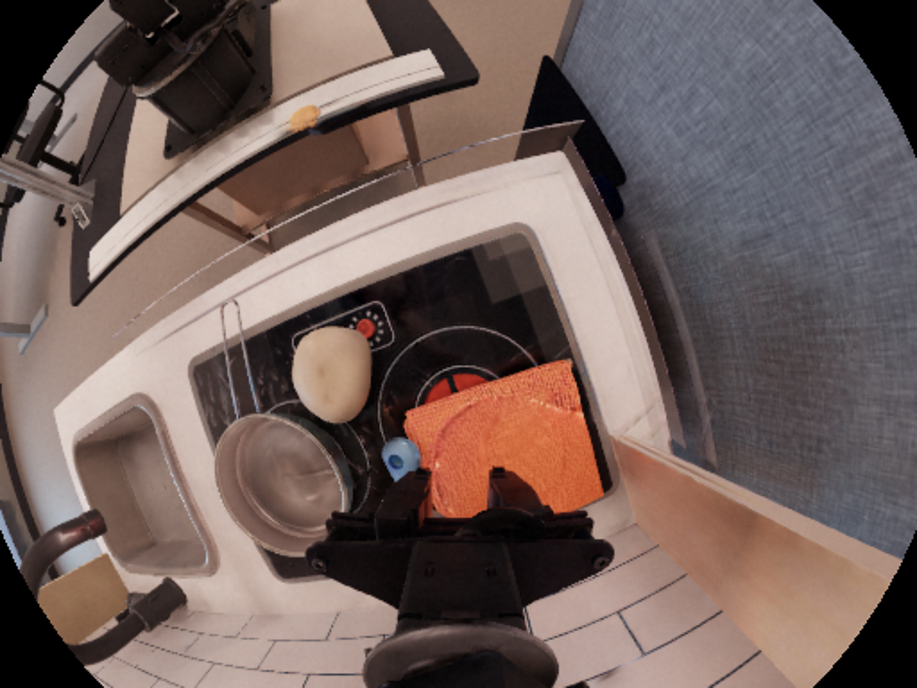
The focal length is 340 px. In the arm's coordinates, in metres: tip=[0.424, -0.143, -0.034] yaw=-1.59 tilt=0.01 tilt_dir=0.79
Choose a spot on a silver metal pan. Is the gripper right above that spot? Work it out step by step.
Silver metal pan: pixel (285, 475)
Going straight down, the gripper lands at: (460, 462)
Error right in the picture: about -0.121 m
Error up in the picture: about -0.019 m
Picture right, in the arm's axes = (cos(yaw), sin(yaw)) = (cos(-1.59), sin(-1.59)) = (-0.019, -1.000)
Picture up, in the arm's axes = (-sin(yaw), cos(yaw)) = (1.000, -0.019)
Move = error right * picture right + error up * picture up = -0.121 * (-0.019, -1.000) + (-0.019) * (1.000, -0.019) = (-0.017, 0.121) m
Target = tip + move = (0.424, -0.143) + (-0.017, 0.121) = (0.407, -0.022) m
Distance to move = sqrt((-0.017)^2 + 0.121^2) = 0.122 m
Lined up (within 0.02 m)? 0.122 >= 0.02, so no
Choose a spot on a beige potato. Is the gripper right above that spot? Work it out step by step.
Beige potato: pixel (344, 375)
Going straight down, the gripper lands at: (460, 462)
Error right in the picture: about -0.060 m
Error up in the picture: about 0.054 m
Picture right, in the arm's axes = (cos(yaw), sin(yaw)) = (cos(-1.59), sin(-1.59)) = (-0.019, -1.000)
Picture up, in the arm's axes = (-sin(yaw), cos(yaw)) = (1.000, -0.019)
Move = error right * picture right + error up * picture up = -0.060 * (-0.019, -1.000) + 0.054 * (1.000, -0.019) = (0.055, 0.059) m
Target = tip + move = (0.424, -0.143) + (0.055, 0.059) = (0.479, -0.084) m
Distance to move = sqrt(0.055^2 + 0.059^2) = 0.081 m
Lined up (within 0.02 m)? 0.081 >= 0.02, so no
